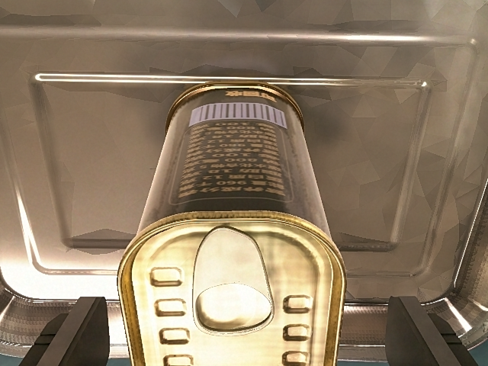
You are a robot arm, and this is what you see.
In my own camera frame, to point at the surface at (357, 207) I have to go up.
Centering the tool tip on the surface at (59, 266) calls for a sideways translation of 8.5cm to the left.
The distance from the fingertips to the surface at (44, 120) is 10.7cm.
To be level with the surface at (357, 207), the gripper must still advance 6.2cm.
In this image, the depth of the surface at (59, 266) is roughly 22.8cm.
